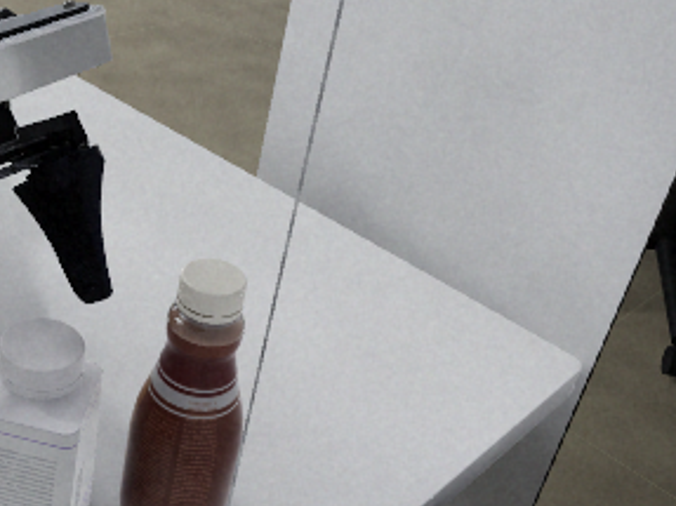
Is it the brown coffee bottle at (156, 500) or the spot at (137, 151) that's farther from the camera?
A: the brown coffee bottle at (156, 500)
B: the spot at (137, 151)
B
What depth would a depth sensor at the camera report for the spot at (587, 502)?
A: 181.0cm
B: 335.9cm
A
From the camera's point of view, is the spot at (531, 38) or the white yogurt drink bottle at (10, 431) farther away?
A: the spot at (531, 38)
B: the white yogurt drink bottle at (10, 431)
A
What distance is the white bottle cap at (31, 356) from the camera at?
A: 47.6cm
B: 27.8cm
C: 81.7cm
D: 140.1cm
A
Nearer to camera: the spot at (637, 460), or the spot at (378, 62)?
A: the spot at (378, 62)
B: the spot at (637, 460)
A
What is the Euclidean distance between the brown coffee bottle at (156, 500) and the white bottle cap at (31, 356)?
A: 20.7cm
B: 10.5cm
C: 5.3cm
B
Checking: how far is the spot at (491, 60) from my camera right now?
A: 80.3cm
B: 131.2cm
A
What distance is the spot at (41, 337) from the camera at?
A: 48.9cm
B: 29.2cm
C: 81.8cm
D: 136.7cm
A
